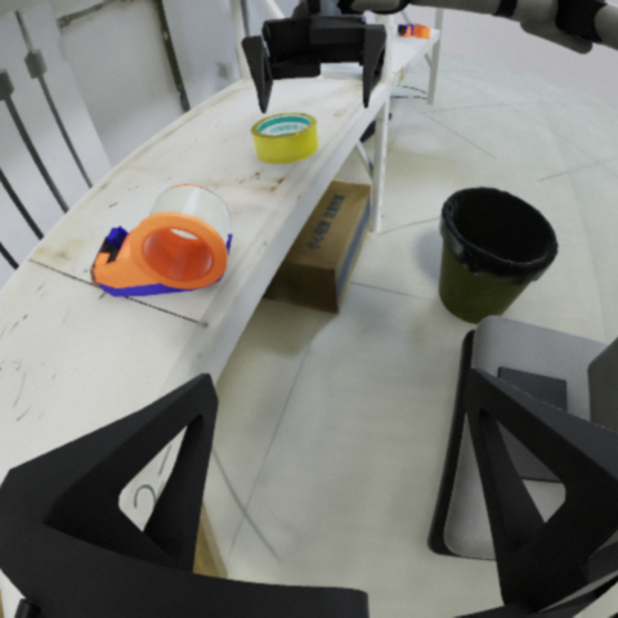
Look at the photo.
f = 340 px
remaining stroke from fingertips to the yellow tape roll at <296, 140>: 38.6 cm
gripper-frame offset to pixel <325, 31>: Left by 1.2 cm, up by 18.5 cm, forward by 25.0 cm
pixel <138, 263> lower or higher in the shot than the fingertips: Higher
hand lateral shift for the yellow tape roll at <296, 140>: Left by 5.5 cm
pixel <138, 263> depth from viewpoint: 26.3 cm
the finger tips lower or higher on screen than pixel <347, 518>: Higher
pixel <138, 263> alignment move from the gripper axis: Left by 17.9 cm, down by 1.4 cm
